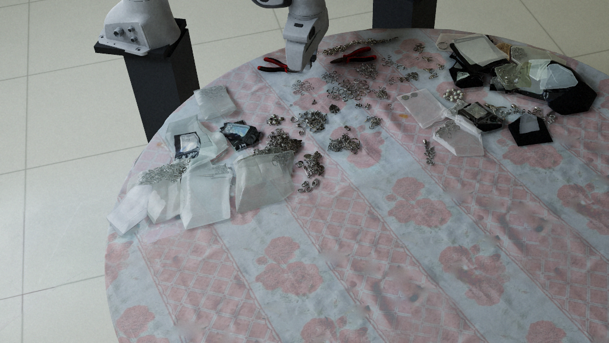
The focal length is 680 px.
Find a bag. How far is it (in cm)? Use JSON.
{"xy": [127, 220], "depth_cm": 139.2}
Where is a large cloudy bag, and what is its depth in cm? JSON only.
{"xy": [263, 181], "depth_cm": 143.0}
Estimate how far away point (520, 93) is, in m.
1.623
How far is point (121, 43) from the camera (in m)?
1.837
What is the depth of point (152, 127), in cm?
203.2
